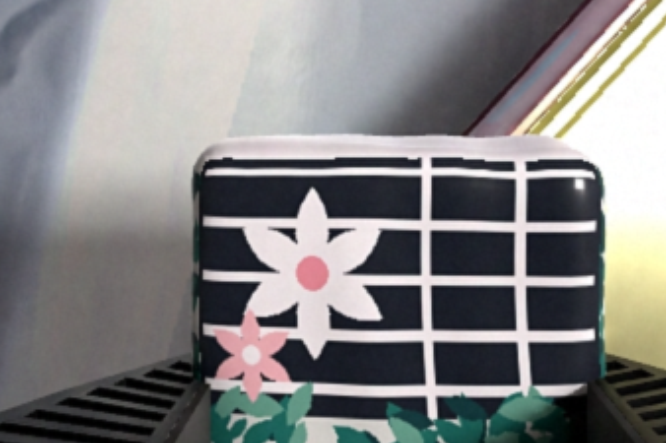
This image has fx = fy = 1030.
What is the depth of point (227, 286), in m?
0.125
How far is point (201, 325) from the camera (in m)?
0.126
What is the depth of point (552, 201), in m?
0.126
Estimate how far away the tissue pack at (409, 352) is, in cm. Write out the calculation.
Physical size ≈ 5.1 cm
Edge pixels: (191, 352), (604, 352)
Size in the image = 604 - 191 = 413 px
Depth = focal length × physical size / size in the image = 1030 × 5.1 / 413 = 12.7 cm
